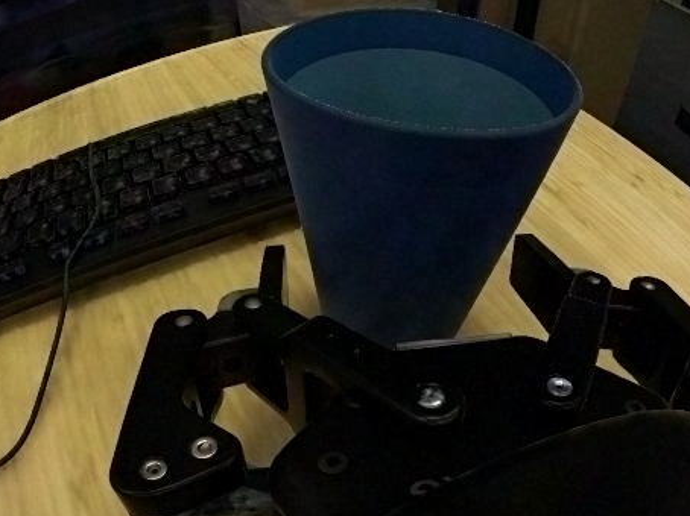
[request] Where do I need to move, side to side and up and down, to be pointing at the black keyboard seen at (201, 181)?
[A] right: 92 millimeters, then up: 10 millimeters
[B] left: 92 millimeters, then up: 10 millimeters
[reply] B
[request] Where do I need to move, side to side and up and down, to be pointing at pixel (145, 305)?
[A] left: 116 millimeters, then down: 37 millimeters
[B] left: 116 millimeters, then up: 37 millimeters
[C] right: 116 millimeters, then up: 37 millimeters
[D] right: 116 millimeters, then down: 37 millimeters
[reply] A
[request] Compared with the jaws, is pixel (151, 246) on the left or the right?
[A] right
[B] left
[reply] B
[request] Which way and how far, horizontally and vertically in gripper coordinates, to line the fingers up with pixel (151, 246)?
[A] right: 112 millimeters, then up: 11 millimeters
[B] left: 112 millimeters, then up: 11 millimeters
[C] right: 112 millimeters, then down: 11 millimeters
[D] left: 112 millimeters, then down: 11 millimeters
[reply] D
